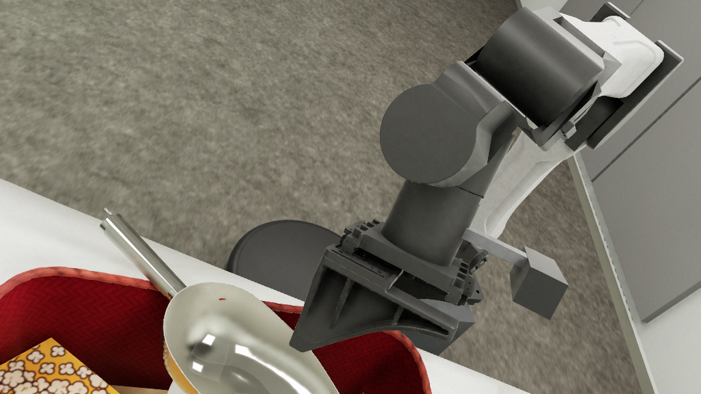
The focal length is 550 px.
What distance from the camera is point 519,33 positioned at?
352mm

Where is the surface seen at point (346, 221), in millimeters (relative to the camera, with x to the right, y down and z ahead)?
(-14, 90, 1974)

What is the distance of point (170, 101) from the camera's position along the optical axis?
1.99m

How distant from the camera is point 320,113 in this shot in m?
2.37

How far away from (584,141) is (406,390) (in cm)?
31.9

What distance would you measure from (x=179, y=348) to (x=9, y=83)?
163.3 centimetres

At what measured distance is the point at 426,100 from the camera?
1.016ft

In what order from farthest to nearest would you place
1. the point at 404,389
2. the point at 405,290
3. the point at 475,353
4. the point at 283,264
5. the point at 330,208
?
the point at 330,208, the point at 475,353, the point at 283,264, the point at 404,389, the point at 405,290

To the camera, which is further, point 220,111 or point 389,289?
point 220,111

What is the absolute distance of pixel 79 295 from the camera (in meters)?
0.44

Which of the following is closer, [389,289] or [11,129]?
[389,289]

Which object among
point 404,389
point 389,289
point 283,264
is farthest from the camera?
point 283,264

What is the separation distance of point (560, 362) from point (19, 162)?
1.87m

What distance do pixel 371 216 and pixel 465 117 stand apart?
1.76 m

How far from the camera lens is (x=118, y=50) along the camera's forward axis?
205.3 centimetres

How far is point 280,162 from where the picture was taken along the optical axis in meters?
2.03

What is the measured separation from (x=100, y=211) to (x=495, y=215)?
1.23 m

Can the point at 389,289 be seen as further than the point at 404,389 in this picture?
No

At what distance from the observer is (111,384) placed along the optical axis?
52.0 cm

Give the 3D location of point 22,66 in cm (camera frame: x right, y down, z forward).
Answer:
(-106.6, -42.7, 178.3)

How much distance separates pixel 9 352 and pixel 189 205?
50.51 inches

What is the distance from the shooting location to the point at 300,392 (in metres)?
0.45

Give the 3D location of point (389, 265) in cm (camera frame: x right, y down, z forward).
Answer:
(2.8, 5.0, 39.5)
